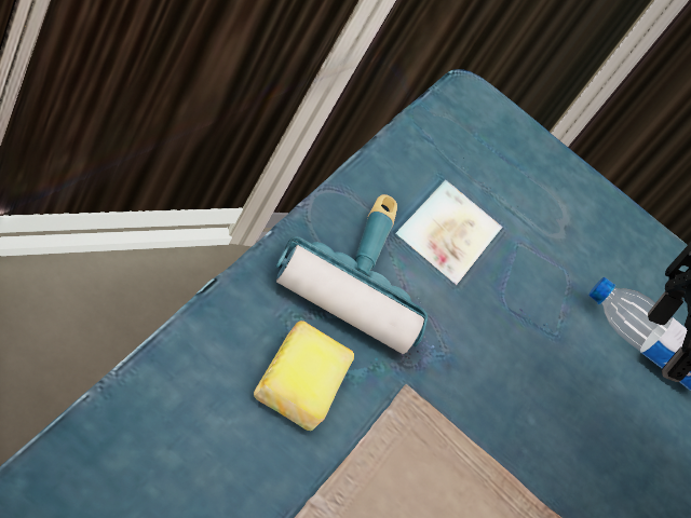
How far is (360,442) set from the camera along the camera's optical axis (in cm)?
113.1

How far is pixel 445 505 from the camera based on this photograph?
113.3 cm

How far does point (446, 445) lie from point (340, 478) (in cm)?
14.2

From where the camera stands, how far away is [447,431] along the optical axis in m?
1.19

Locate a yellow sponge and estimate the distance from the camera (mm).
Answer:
(292, 378), 1112 mm

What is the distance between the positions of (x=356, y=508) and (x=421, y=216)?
43.5cm

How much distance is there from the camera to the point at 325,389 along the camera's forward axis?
1123mm

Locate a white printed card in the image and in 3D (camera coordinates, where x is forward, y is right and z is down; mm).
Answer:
[451, 253], at (1376, 129, -7)

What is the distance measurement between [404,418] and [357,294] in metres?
0.14

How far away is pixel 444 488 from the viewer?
3.759 ft

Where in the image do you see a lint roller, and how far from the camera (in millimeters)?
[377, 304], 1204 millimeters

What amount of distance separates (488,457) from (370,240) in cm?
27.5

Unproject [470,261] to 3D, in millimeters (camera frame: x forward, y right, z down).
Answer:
(1381, 151, 3)

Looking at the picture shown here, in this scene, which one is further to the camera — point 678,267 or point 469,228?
point 469,228

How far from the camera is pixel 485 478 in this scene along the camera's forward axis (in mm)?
1180

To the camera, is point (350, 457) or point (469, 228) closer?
point (350, 457)

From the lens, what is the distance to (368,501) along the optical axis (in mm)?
1091

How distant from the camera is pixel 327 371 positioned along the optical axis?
1.14m

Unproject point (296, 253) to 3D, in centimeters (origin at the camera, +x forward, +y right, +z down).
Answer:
(119.5, -5.2, -0.6)
